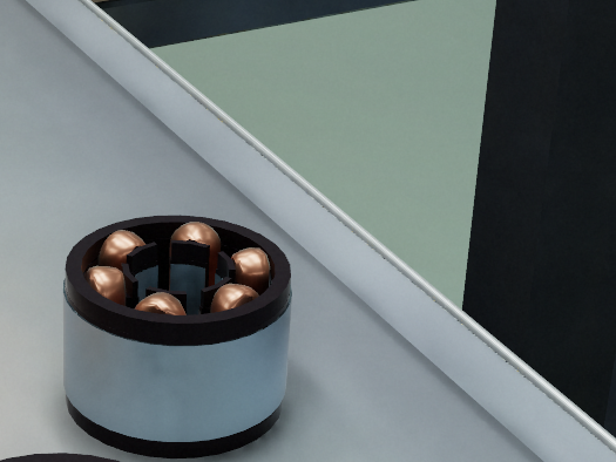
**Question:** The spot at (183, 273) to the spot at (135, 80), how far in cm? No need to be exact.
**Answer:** 11

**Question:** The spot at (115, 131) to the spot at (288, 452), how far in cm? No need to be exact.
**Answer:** 12

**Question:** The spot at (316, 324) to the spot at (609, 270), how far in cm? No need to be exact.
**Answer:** 59

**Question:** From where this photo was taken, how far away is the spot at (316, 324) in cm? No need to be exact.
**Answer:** 33

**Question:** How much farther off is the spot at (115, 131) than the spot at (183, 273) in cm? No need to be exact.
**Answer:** 9

